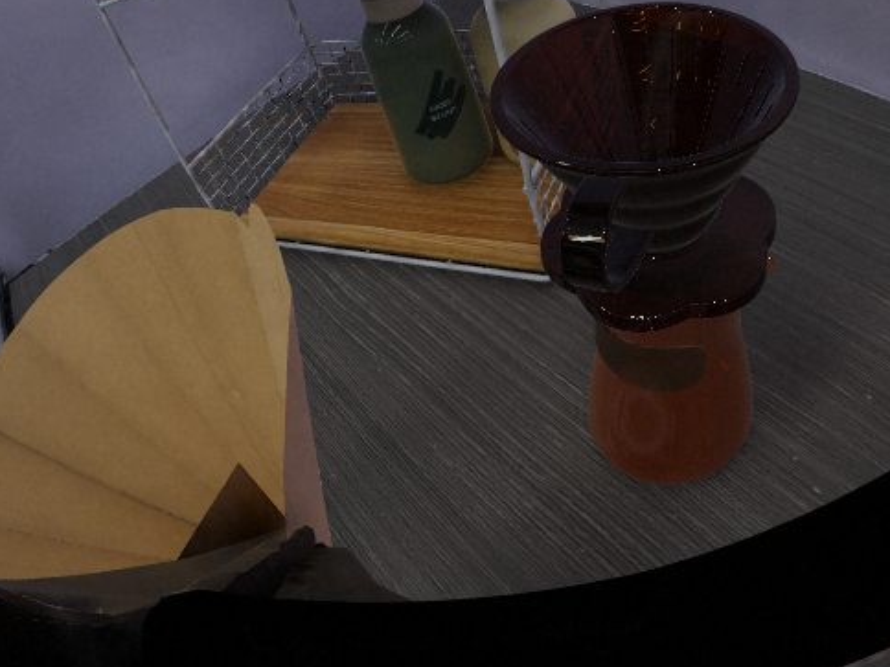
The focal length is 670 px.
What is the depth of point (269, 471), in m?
0.16
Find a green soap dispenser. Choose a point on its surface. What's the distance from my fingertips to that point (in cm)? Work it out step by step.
Where the fingertips would meet: at (308, 527), depth: about 9.6 cm
Green soap dispenser: at (427, 68), depth: about 45.2 cm
Forward = object depth - fingertip depth = 45.2 - 9.6 = 35.6 cm
Right of the fingertips: about 4.6 cm
Down from the fingertips: about -16.9 cm
Total distance = sqrt(forward^2 + right^2 + down^2) = sqrt(35.6^2 + 4.6^2 + (-16.9)^2) = 39.7 cm
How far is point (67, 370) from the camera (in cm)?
15.7
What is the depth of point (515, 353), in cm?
40.1
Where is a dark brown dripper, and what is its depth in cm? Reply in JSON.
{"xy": [653, 149], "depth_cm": 25.3}
